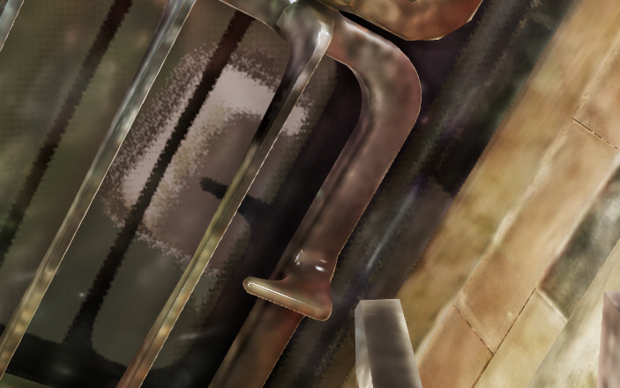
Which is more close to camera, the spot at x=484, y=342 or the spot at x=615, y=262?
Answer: Closer: the spot at x=615, y=262
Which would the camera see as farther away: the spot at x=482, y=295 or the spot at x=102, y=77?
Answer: The spot at x=482, y=295 is the farther one.
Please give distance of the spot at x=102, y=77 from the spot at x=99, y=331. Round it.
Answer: Estimated: 11 cm.
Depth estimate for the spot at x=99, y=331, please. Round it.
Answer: Roughly 47 cm from the viewpoint.
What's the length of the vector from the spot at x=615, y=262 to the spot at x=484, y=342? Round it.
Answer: They're about 15 cm apart.
